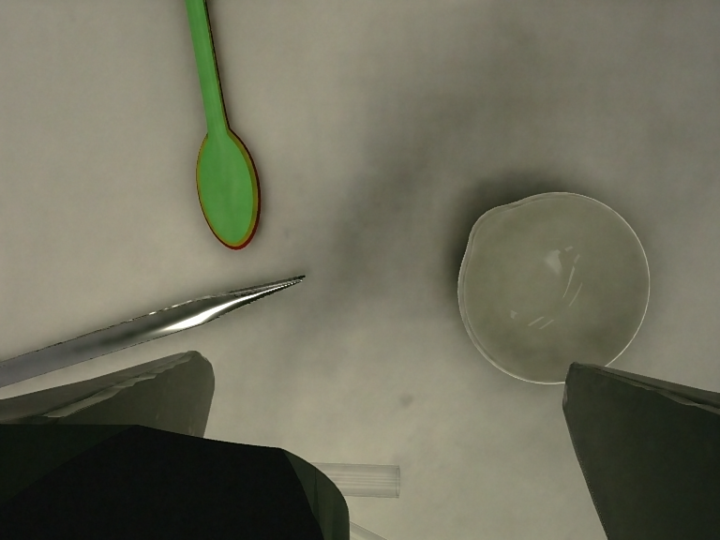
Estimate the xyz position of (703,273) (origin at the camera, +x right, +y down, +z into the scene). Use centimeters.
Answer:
(13.2, 0.1, 23.4)

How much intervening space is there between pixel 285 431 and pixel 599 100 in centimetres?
17.1

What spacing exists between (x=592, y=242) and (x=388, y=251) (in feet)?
0.242

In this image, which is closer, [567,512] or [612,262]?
[612,262]

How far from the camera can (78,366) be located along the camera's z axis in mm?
228

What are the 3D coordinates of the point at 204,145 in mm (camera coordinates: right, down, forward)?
(-54, -43, 213)

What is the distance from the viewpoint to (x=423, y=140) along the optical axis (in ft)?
0.734

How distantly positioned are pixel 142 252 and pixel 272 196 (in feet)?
0.170

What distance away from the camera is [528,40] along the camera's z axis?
0.221 meters

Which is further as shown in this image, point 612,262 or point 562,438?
point 562,438

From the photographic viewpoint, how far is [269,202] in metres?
0.224

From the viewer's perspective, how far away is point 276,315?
0.229 metres

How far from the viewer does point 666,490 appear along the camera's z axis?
0.096 metres

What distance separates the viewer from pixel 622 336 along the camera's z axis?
0.689 ft

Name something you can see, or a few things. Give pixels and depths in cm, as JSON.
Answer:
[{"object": "green spoon", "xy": [230, 187], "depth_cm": 21.8}, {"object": "round dish", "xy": [577, 275], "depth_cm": 22.8}, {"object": "metal tweezers", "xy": [29, 369], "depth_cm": 22.4}]

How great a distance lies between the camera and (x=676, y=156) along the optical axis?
0.228 metres

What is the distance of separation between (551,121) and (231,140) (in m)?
0.117
